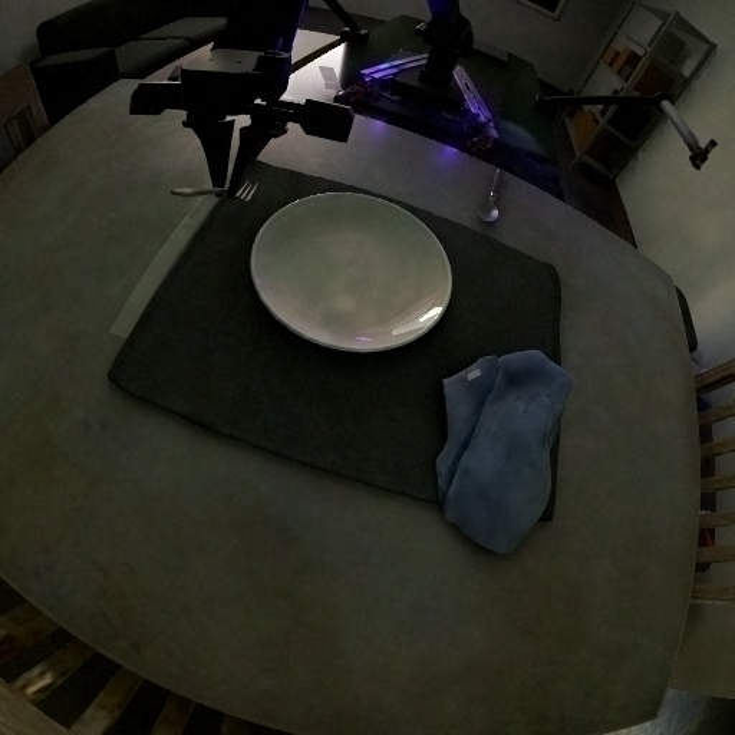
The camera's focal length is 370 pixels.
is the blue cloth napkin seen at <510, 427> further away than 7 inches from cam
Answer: yep
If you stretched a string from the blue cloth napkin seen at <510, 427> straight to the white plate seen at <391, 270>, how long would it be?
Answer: 7.5 inches
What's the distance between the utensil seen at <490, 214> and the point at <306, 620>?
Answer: 19.9 inches
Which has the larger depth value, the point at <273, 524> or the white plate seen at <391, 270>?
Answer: the white plate seen at <391, 270>
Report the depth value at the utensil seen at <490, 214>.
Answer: 17.9 inches
